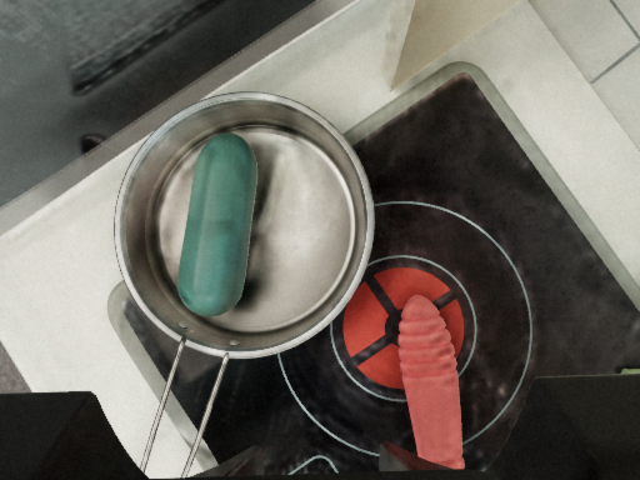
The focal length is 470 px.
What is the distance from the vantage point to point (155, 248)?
19.9cm

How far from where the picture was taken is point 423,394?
179 millimetres

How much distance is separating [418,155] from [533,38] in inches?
2.93

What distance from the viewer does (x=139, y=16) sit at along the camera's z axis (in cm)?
25.8

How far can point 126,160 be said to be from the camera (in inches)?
8.20

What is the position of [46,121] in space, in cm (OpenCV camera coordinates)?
(-17.0, -7.3, 28.9)

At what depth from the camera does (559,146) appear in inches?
7.98

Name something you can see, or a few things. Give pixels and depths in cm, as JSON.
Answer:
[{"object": "red handled fork", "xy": [425, 336], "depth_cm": 18.2}]

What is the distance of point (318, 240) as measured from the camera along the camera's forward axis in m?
0.20

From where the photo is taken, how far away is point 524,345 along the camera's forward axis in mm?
194

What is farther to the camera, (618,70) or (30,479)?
(618,70)

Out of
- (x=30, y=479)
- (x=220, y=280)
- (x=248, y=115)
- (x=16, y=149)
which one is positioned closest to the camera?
(x=30, y=479)

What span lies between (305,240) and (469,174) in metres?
0.08

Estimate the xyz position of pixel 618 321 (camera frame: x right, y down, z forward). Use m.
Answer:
(0.124, 0.034, 0.193)

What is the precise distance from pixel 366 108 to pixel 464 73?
44 mm

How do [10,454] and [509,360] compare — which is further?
[509,360]

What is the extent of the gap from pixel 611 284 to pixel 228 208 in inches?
6.32

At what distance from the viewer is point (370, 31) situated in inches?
8.20
